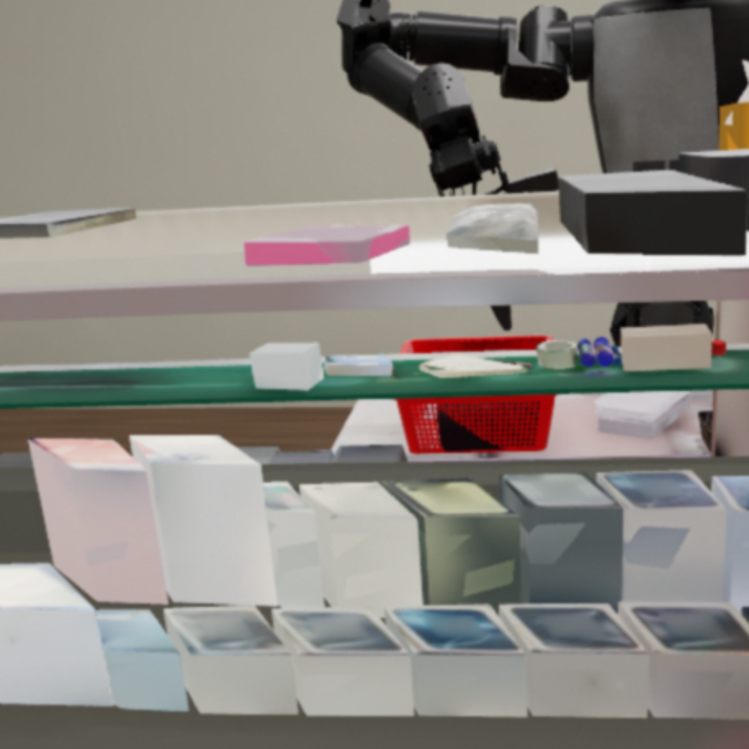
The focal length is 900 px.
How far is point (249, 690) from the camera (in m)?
0.733
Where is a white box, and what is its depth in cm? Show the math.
Location: (38, 663)
Edge pixels: (13, 564), (13, 703)
Span in the image = 703 - 564 = 139 px
Physical span ≈ 12.0 cm
Depth = focal length · physical span / span in the image = 900 · 12.0 / 139 = 77.7 cm
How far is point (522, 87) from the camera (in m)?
1.508
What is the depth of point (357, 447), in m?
1.140
